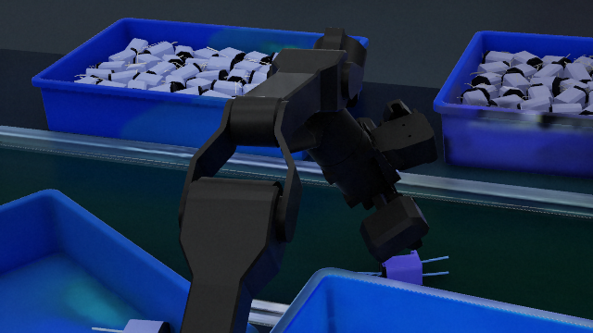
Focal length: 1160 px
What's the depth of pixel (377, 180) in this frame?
That's 116cm.
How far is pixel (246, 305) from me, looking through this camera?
Pixel (246, 305) sits about 84cm away.
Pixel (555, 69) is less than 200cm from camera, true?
yes
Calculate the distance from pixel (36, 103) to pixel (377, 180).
approx 79cm
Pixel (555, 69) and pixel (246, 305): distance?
roughly 89cm
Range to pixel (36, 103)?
Roughly 178cm from the viewpoint.
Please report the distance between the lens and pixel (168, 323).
Looks like 117cm.
